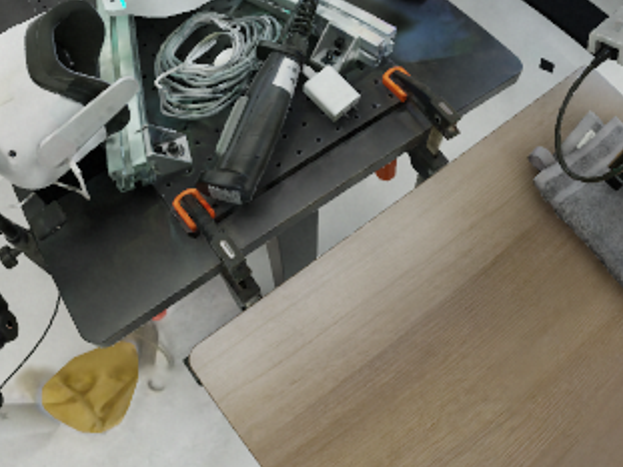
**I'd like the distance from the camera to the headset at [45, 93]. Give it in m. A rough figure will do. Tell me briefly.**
About 0.38 m.

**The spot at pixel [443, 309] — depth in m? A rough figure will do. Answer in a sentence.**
It's about 0.47 m away.

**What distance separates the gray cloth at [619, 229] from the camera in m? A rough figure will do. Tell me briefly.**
About 0.49 m from the camera.

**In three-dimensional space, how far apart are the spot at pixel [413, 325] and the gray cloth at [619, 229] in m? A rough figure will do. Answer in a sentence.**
It comes to 0.26 m.

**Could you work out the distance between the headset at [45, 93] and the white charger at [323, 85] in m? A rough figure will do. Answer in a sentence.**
It's about 0.27 m.

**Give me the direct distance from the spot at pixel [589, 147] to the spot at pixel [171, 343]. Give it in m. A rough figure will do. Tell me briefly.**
0.97 m or so.

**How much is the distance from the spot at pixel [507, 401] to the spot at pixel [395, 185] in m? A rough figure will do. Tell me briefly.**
roughly 0.95 m

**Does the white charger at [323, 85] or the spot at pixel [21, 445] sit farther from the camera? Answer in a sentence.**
The spot at pixel [21, 445] is the more distant one.

